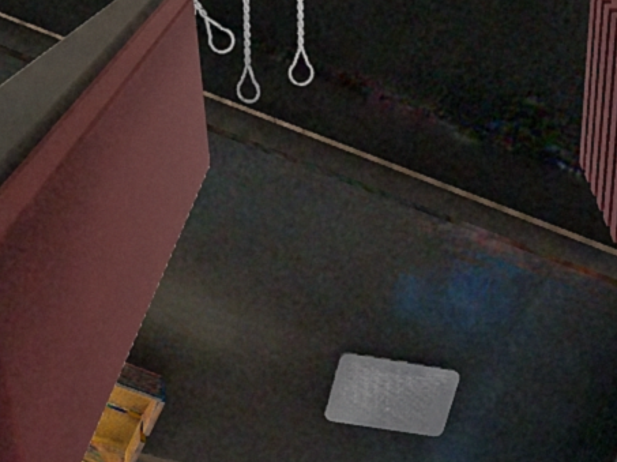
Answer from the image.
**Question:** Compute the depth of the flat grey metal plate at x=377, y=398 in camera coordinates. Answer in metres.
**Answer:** about 0.318 metres

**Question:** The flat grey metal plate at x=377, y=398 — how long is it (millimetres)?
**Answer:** about 38 millimetres

